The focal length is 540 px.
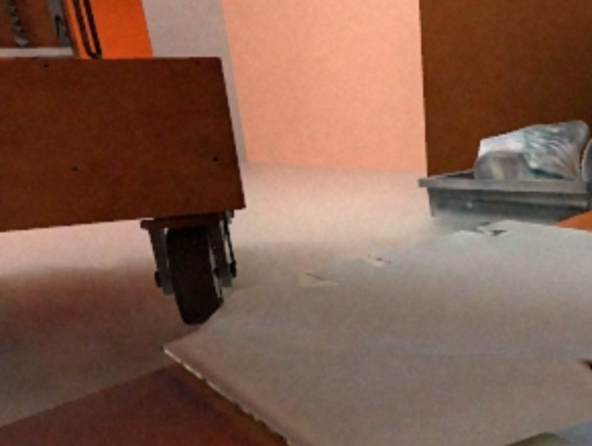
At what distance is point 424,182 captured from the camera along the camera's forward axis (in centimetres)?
132.7

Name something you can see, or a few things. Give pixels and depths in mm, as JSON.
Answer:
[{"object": "white cardboard sheet", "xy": [424, 343], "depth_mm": 254}]

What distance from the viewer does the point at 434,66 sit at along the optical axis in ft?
5.561

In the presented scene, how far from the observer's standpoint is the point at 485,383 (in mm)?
205

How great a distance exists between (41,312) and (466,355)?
2.762 ft

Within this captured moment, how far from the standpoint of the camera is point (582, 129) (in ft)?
3.721

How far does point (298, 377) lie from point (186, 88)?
1.477 ft

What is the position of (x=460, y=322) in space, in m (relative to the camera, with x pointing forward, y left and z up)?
(0.273, -0.088, -0.053)

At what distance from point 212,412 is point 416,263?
0.697 ft

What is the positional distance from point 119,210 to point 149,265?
54.9 centimetres

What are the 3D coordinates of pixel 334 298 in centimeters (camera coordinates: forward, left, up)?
(34.1, -2.6, -4.8)

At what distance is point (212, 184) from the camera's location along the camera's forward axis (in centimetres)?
64.7

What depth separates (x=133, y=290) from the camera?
1010 millimetres

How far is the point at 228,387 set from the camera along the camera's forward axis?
0.784 feet

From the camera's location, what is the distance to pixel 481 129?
158.7 centimetres
